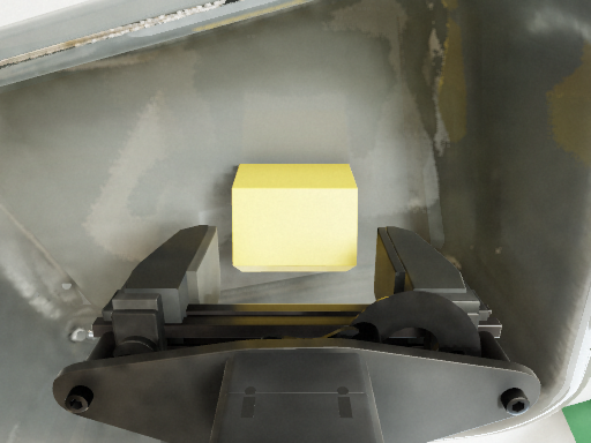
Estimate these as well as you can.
the yellow block seen at (294,207) z distance from camera: 14.9 cm
the spot at pixel (110,320) camera distance: 11.4 cm
the spot at pixel (276,391) depth (from camera): 8.3 cm
